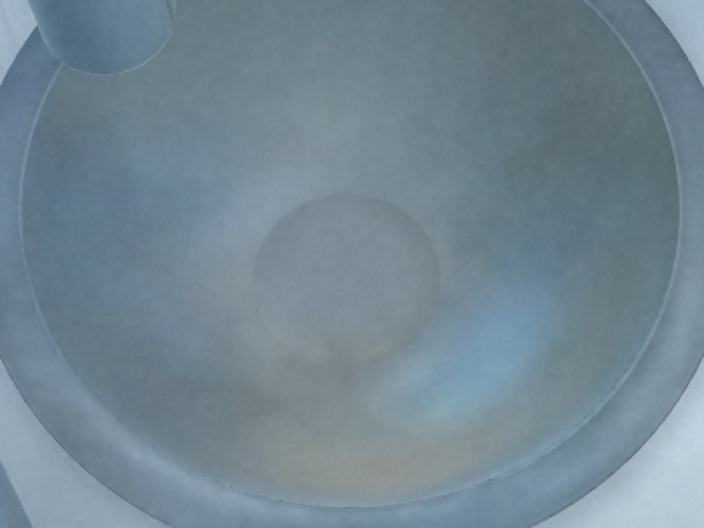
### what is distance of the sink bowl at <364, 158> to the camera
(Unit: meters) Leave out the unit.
0.346

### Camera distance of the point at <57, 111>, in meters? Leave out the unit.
0.294

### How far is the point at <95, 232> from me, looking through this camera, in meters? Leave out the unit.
0.310

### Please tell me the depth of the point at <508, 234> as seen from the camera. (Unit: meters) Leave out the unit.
0.333

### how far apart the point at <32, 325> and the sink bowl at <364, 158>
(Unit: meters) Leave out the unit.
0.111

